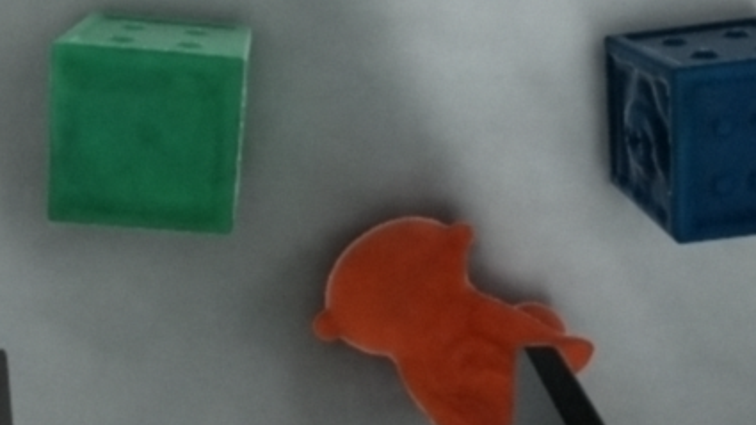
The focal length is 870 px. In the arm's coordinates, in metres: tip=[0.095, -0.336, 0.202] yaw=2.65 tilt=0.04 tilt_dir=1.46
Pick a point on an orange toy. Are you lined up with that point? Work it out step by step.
Orange toy: at (433, 349)
Spot straight below the gripper: (269, 127)
Error right in the image ≈ 0.054 m
Error up in the image ≈ -0.067 m
Image right, in the arm's axes = (cos(yaw), sin(yaw)) = (cos(2.65), sin(2.65)) = (-0.882, 0.472)
Image up, in the arm's axes = (-sin(yaw), cos(yaw)) = (-0.472, -0.882)
Move = error right × image right + error up × image up = 0.054 × (-0.882, 0.472) + (-0.067) × (-0.472, -0.882) = (-0.016, 0.085) m
Goal = tip + move = (0.095, -0.336) + (-0.016, 0.085) = (0.079, -0.251) m
Length of the move = √((-0.016)² + 0.085²) = 0.086 m
Lined up (within 0.02 m)? 0.086 ≥ 0.02, so no
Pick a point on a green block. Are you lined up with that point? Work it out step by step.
Green block: at (143, 86)
Spot straight below the gripper: (269, 127)
Error right in the image ≈ -0.035 m
Error up in the image ≈ 0.028 m
Image right, in the arm's axes = (cos(yaw), sin(yaw)) = (cos(2.65), sin(2.65)) = (-0.882, 0.472)
Image up, in the arm's axes = (-sin(yaw), cos(yaw)) = (-0.472, -0.882)
Move = error right × image right + error up × image up = -0.035 × (-0.882, 0.472) + 0.028 × (-0.472, -0.882) = (0.018, -0.041) m
Goal = tip + move = (0.095, -0.336) + (0.018, -0.041) = (0.113, -0.377) m
Length of the move = √(0.018² + (-0.041)²) = 0.045 m
Lined up (within 0.02 m)? 0.045 ≥ 0.02, so no
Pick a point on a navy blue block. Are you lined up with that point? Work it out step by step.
Navy blue block: at (724, 168)
Spot straight below the gripper: (269, 127)
Error right in the image ≈ 0.134 m
Error up in the image ≈ 0.002 m
Image right, in the arm's axes = (cos(yaw), sin(yaw)) = (cos(2.65), sin(2.65)) = (-0.882, 0.472)
Image up, in the arm's axes = (-sin(yaw), cos(yaw)) = (-0.472, -0.882)
Move = error right × image right + error up × image up = 0.134 × (-0.882, 0.472) + 0.002 × (-0.472, -0.882) = (-0.119, 0.061) m
Goal = tip + move = (0.095, -0.336) + (-0.119, 0.061) = (-0.024, -0.275) m
Length of the move = √((-0.119)² + 0.061²) = 0.134 m
Lined up (within 0.02 m)? 0.134 ≥ 0.02, so no
